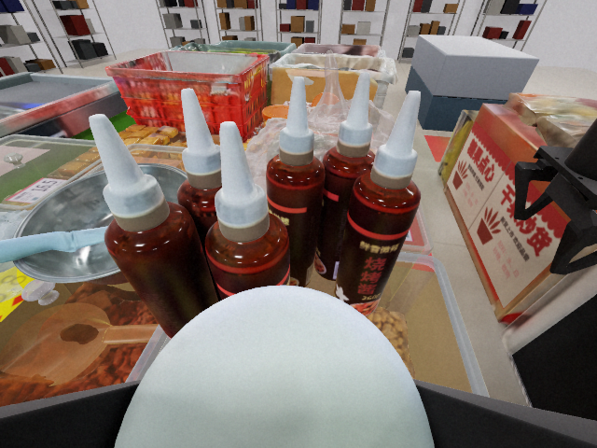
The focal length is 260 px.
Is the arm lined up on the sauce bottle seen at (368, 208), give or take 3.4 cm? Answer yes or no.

No.

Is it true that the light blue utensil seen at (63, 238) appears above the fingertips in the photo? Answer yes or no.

Yes.

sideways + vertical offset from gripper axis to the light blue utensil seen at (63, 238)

24.6 cm to the left, 3.9 cm up.

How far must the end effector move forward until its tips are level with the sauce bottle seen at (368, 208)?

About 11.6 cm.

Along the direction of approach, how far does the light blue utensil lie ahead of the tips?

About 21.1 cm.

